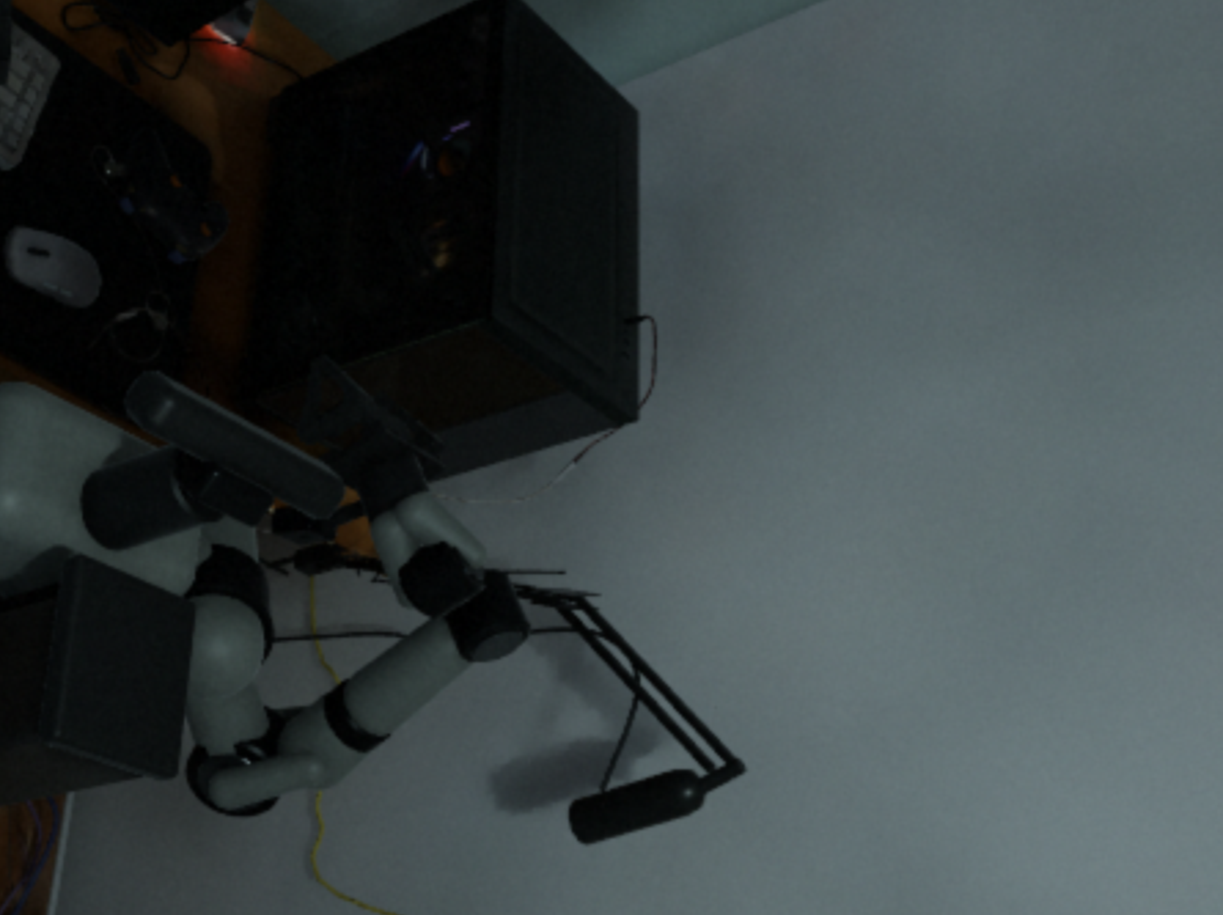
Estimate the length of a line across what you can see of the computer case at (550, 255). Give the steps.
True size ≈ 51.0 cm
Opposite edges: (454, 474), (622, 96)
Size in the image = √((622 − 454)² + (474 − 96)²) = 414 px
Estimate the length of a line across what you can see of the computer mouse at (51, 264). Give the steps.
True size ≈ 10.5 cm
Opposite edges: (5, 243), (98, 287)
Size in the image = √((98 − 5)² + (287 − 243)²) = 103 px
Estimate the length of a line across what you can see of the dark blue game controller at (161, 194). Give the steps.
True size ≈ 13.6 cm
Opposite edges: (126, 157), (211, 248)
Size in the image = √((211 − 126)² + (248 − 157)²) = 125 px
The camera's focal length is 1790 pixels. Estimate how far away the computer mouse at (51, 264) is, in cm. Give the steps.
Distance from the camera = focal length × true size ÷ size in the image = 1790 × 10.5 ÷ 103 = 182.5 cm
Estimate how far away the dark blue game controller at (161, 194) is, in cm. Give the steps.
Distance from the camera = focal length × true size ÷ size in the image = 1790 × 13.6 ÷ 125 = 194.8 cm
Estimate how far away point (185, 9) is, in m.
2.024
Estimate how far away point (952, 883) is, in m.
1.766
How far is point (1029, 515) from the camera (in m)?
1.878
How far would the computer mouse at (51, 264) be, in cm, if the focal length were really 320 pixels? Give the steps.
Distance from the camera = focal length × true size ÷ size in the image = 320 × 10.5 ÷ 103 = 32.6 cm
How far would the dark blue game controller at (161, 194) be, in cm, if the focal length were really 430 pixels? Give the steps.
Distance from the camera = focal length × true size ÷ size in the image = 430 × 13.6 ÷ 125 = 46.8 cm
